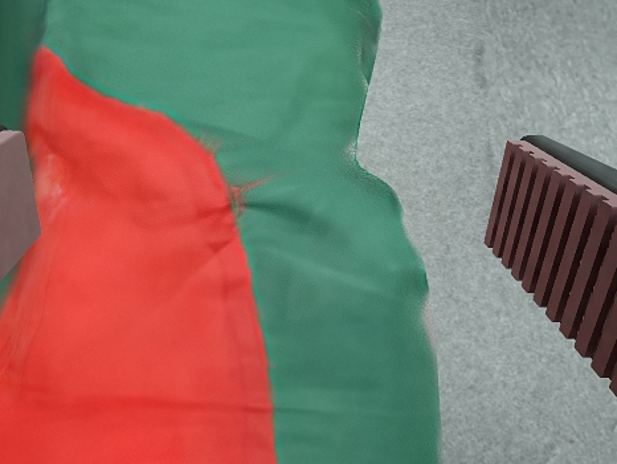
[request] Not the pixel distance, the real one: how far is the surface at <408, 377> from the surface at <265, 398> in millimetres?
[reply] 61mm
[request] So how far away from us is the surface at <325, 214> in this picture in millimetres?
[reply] 238mm
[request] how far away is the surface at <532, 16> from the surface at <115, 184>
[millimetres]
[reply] 1440mm
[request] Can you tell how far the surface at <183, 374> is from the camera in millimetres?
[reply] 235mm
